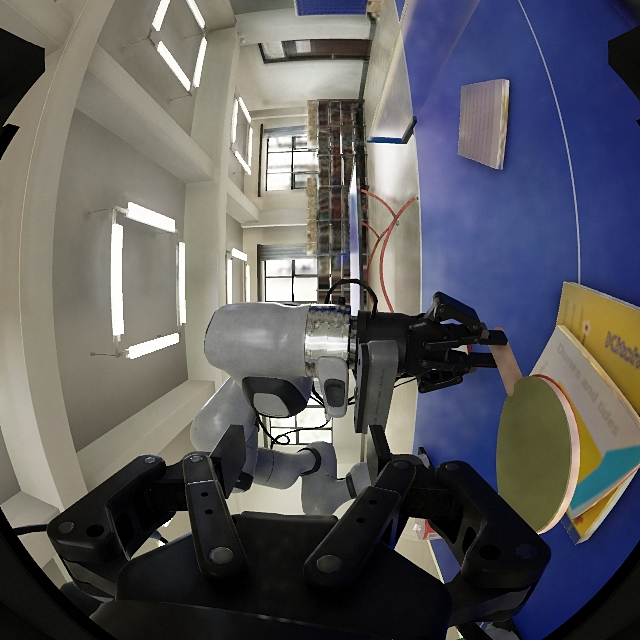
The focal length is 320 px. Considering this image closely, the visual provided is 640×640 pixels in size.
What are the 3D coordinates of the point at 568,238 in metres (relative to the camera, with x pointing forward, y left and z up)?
(0.318, -0.318, 0.104)

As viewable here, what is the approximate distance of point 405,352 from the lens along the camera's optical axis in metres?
0.332

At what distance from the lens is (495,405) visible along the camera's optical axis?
0.524 m

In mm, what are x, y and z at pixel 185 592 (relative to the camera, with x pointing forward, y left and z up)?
(51, 31, -62)

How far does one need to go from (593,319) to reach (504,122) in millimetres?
368

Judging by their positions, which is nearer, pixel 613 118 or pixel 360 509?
pixel 360 509

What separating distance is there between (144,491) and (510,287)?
1.836 feet

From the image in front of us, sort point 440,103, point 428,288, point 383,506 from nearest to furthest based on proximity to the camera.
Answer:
point 383,506
point 440,103
point 428,288

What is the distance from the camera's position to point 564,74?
241 millimetres

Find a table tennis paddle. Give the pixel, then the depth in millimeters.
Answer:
[546, 434], 214 millimeters

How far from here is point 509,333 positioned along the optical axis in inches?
19.13

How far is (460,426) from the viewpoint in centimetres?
68.4

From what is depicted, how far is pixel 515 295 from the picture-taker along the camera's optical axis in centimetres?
46.5

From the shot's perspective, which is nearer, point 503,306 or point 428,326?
point 428,326

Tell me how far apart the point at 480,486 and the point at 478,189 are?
642mm

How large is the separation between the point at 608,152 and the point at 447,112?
56.9cm

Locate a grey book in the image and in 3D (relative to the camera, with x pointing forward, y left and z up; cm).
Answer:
(479, 137), at (50.0, -30.8, 35.3)

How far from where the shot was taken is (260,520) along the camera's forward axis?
0.081 metres

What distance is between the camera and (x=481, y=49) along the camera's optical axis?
0.420 metres
